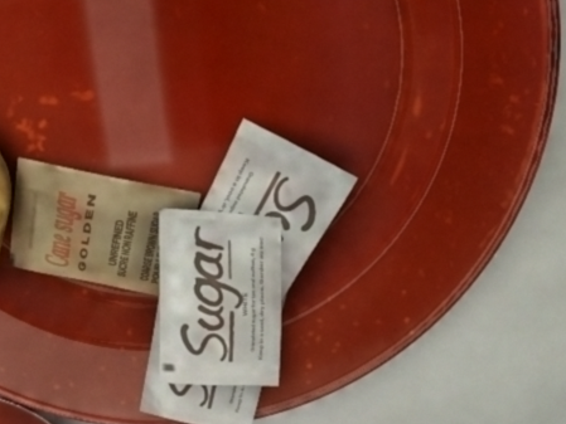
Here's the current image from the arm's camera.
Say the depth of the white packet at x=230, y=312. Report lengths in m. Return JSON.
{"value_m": 0.19}
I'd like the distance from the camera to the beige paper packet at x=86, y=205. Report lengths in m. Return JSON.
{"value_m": 0.18}
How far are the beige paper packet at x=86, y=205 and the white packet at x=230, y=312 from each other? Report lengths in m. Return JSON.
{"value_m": 0.06}
